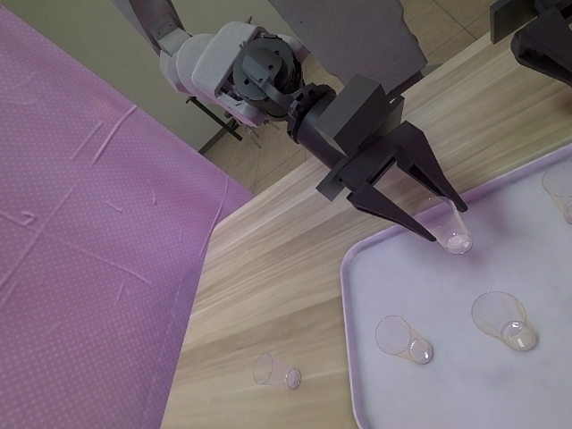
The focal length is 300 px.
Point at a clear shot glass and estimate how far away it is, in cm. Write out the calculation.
Location: (262, 373)
Opposite edges: (253, 367), (300, 374)
Span in the image = √((300 - 253)² + (374 - 367)²) = 48 px
Actual span ≈ 5.8 cm
Depth = focal length · actual span / span in the image = 300 · 5.8 / 48 = 36.2 cm
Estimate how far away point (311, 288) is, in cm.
43.9
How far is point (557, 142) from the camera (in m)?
0.301
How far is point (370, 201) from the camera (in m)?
0.244
